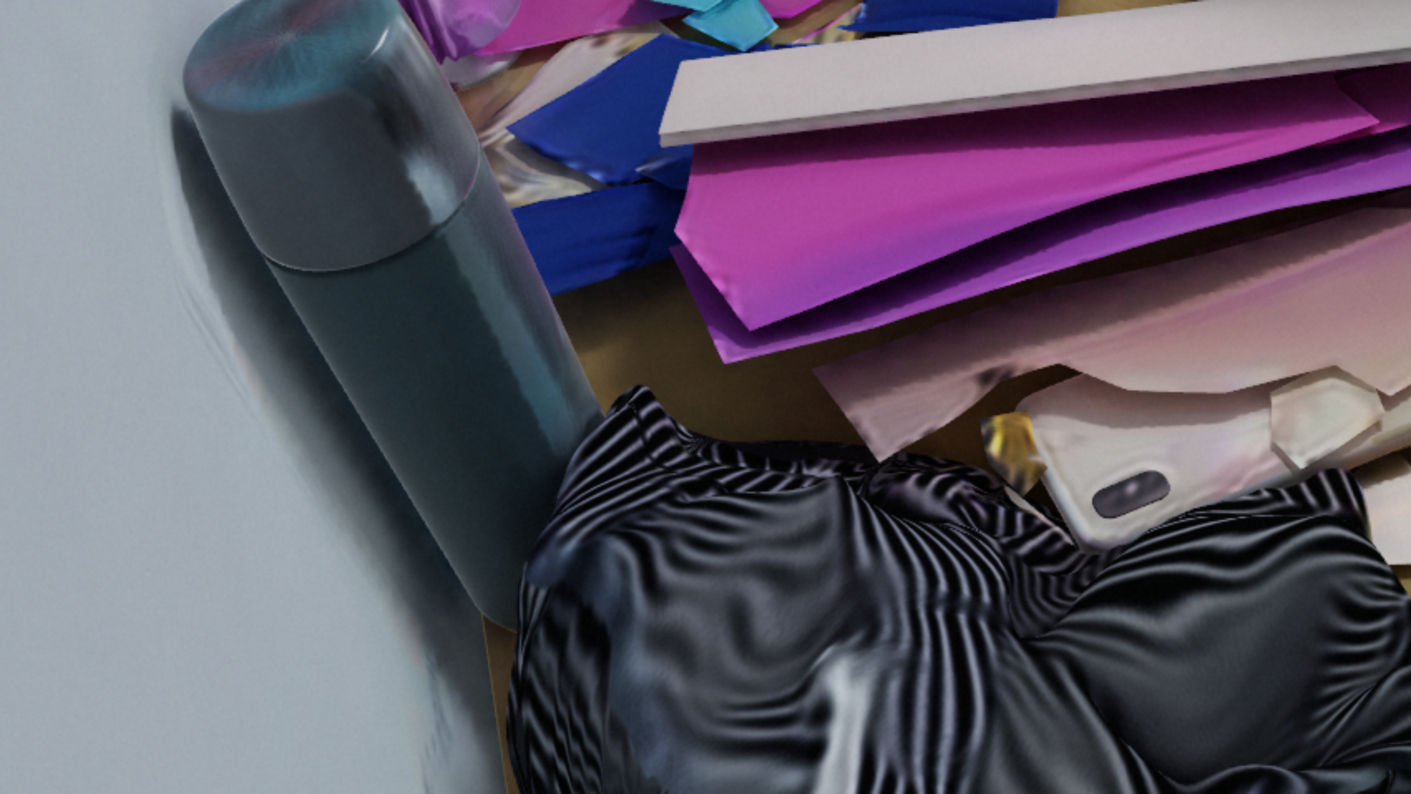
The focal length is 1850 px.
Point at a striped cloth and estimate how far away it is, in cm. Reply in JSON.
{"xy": [1270, 773], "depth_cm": 45.2}
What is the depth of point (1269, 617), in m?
0.516
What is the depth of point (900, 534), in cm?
53.4
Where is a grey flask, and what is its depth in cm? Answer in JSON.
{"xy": [432, 316], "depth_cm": 50.5}
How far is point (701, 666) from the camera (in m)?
0.505
